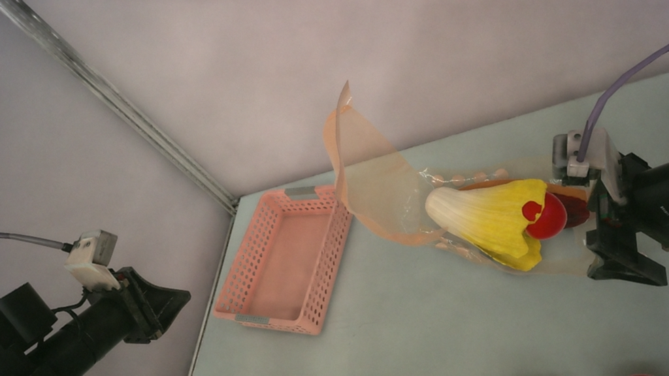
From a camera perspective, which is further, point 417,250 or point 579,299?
point 417,250

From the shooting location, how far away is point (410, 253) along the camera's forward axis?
2.520 feet

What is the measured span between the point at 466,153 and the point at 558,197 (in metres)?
0.218

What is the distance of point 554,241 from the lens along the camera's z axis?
0.658m

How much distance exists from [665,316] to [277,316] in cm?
61.9

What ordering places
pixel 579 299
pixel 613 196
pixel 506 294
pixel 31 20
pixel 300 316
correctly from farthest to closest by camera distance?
pixel 31 20
pixel 300 316
pixel 506 294
pixel 579 299
pixel 613 196

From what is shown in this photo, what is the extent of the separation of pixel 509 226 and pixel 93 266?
22.08 inches

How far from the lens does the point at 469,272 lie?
69.3cm

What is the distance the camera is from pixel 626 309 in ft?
1.833

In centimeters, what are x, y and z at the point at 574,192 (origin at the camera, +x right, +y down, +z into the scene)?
(38.5, 0.8, 66.2)

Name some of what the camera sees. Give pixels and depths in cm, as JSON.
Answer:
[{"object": "pink plastic basket", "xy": [297, 254], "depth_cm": 89.5}, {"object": "red fake apple", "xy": [553, 219], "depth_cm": 59.7}]

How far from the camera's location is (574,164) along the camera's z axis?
0.372 m

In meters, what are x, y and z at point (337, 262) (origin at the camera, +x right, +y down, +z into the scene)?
(0.006, 0.148, 0.817)

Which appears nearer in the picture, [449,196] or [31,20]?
[449,196]

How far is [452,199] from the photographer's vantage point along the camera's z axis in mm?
686

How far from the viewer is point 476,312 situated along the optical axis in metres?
0.649

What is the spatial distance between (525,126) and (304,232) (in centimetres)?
50.9

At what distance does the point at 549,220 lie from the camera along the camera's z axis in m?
0.598
